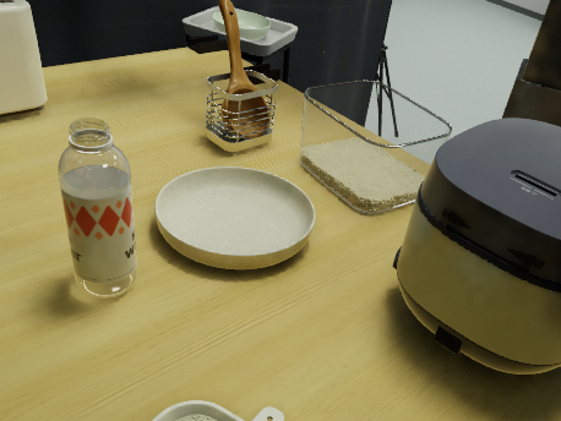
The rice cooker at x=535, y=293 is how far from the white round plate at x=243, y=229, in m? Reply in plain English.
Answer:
About 0.394 m apart.
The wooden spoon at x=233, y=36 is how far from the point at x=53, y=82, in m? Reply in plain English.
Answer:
About 0.366 m apart.
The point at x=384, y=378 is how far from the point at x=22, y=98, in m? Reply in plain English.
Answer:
About 0.719 m apart.
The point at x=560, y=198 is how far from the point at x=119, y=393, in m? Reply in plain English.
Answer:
About 0.459 m apart.
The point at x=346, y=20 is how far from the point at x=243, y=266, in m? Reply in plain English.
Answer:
About 1.621 m apart.
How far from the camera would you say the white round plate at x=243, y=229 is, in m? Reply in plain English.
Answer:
Approximately 0.772 m.
